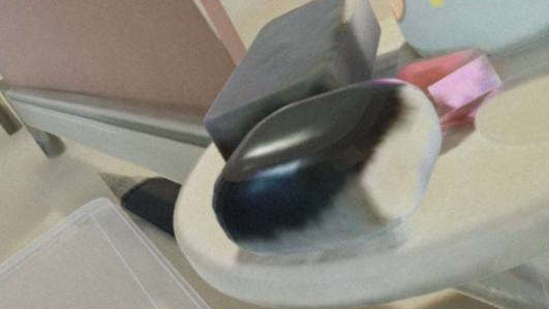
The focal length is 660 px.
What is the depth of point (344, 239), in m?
0.155
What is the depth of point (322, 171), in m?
0.151
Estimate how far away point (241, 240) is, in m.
0.171
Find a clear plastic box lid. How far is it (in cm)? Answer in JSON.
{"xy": [119, 292], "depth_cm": 55.1}
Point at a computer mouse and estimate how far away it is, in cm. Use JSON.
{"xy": [277, 207], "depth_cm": 15.8}
